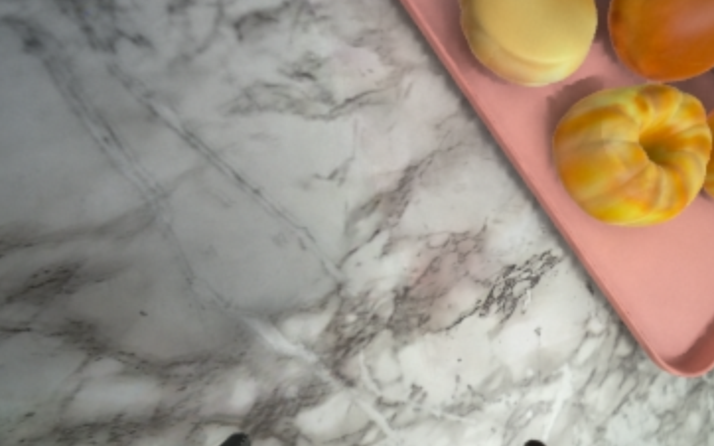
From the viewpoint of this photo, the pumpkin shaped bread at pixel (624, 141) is 6.6 inches away.
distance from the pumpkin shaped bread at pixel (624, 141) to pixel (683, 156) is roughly 1.9 inches
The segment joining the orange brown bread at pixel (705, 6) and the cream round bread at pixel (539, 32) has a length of 4.4 inches.
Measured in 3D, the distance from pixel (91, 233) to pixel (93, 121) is 2.2 inches.
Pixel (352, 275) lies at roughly 7.1 inches from the camera.
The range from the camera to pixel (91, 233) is 6.9 inches.
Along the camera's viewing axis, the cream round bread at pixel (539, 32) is 6.8 inches out.
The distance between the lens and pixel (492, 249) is 7.4 inches.
